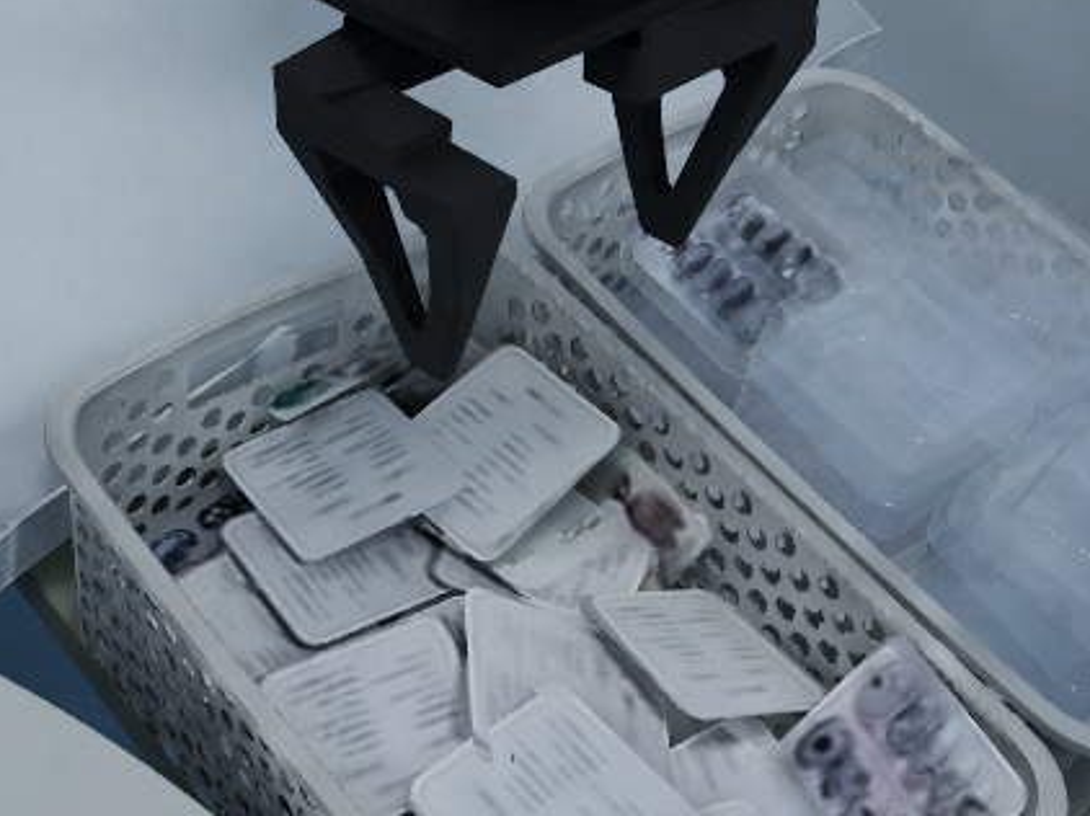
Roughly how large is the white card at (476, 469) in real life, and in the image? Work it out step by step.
Real size ~ 6.8 cm
Endpoints: (428, 517), (564, 382)
Apparent size = sqrt((564 - 428)**2 + (517 - 382)**2) = 192 px
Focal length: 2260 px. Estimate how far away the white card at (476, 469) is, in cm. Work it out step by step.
Depth = focal length * real size / apparent size = 2260 * 6.8 / 192 = 80.0 cm
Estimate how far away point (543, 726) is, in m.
0.67
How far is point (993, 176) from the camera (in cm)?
87.6
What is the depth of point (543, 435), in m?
0.76
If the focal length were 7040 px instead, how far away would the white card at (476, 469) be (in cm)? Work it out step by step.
Depth = focal length * real size / apparent size = 7040 * 6.8 / 192 = 249.3 cm
